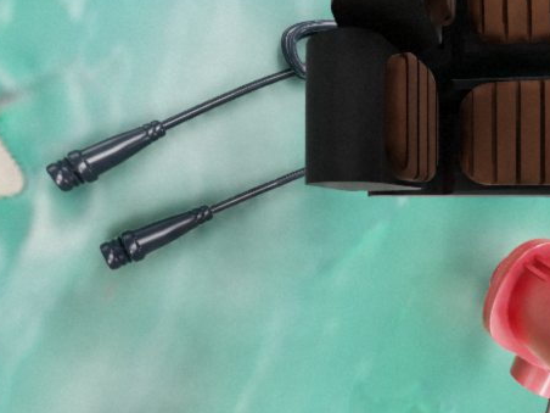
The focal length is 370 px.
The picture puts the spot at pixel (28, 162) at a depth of 140 millimetres.
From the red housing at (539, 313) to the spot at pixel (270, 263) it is 108 millimetres.
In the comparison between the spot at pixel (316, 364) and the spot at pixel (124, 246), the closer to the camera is the spot at pixel (124, 246).
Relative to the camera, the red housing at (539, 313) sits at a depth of 129 millimetres.
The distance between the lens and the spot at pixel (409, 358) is 187 millimetres.
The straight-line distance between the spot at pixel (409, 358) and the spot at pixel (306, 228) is 91 millimetres.
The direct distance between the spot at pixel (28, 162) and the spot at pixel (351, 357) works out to 157 millimetres.
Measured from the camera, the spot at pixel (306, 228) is 169 millimetres away.
